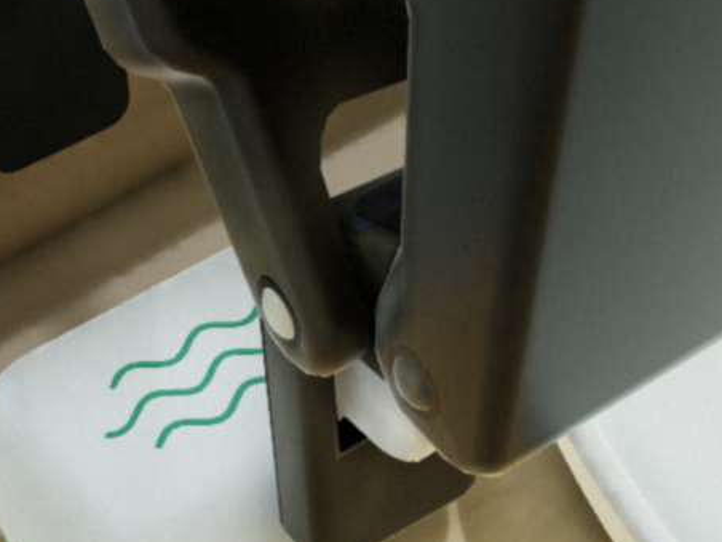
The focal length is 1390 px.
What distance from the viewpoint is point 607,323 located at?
3.40 inches

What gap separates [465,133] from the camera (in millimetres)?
74

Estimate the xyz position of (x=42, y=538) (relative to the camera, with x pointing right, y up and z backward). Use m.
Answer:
(-0.036, -0.030, -0.154)

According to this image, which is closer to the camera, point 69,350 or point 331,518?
point 331,518

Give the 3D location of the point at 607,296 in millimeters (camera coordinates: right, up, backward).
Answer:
(15, -2, -84)

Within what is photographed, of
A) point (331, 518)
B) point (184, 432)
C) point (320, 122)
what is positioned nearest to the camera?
point (320, 122)

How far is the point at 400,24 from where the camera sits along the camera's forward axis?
0.105 metres

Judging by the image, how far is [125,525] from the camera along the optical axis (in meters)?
0.151

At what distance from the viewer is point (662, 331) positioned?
9.2cm

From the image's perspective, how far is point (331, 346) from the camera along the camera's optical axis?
0.347 feet

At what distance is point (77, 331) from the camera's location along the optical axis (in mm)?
173

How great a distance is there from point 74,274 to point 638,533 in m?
0.325

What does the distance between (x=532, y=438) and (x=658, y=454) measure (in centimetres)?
8.7

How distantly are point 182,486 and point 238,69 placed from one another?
0.068m

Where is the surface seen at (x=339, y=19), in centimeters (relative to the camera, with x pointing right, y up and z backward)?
(-0.2, 1.8, -10.2)

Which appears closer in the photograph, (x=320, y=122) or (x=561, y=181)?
(x=561, y=181)

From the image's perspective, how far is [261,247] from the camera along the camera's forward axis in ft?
0.348

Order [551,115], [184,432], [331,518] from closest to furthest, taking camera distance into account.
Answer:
1. [551,115]
2. [331,518]
3. [184,432]

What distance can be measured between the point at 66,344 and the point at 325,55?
3.14 inches

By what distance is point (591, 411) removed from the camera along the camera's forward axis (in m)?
0.094

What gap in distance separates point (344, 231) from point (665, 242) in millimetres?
29

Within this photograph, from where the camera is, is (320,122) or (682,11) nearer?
(682,11)

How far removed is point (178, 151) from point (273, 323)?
378 mm
